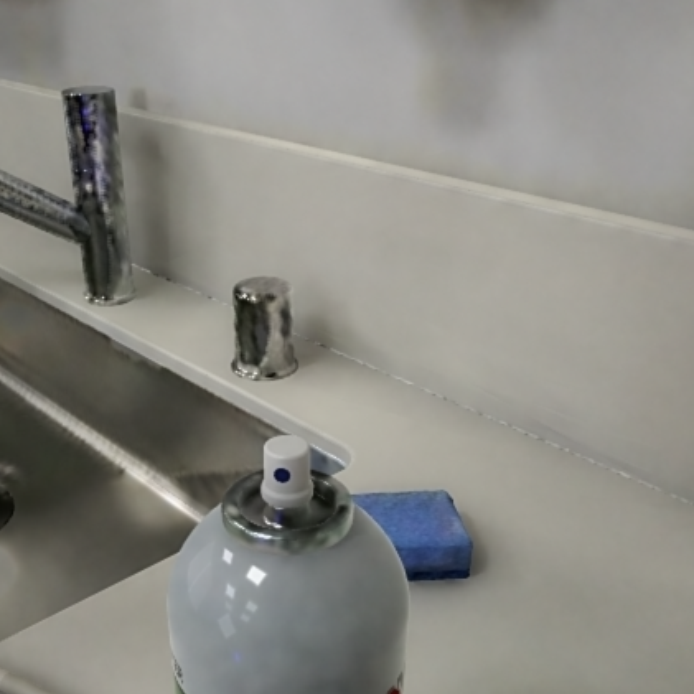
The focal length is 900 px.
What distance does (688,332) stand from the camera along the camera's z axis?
51.6 cm

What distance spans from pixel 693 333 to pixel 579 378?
7.8cm

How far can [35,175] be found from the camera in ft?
3.298

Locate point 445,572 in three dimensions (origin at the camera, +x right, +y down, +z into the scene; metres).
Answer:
(0.051, 0.117, 0.464)

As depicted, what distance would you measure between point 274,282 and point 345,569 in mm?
478

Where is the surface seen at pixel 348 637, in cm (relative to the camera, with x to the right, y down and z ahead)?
(0.0, 6.8, 20.5)

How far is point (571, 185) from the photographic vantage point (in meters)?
0.563

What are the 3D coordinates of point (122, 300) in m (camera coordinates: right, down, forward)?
(-0.203, -0.041, 0.810)

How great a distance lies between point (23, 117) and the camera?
0.986m

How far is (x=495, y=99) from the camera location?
1.916 ft

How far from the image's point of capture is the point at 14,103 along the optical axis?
99.2 cm

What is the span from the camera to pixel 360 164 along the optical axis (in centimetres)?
65.7

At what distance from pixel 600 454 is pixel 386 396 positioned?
155 millimetres

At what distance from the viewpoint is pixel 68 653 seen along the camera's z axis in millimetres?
404

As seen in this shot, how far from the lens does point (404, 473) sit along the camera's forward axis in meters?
0.561

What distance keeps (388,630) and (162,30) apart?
697 mm
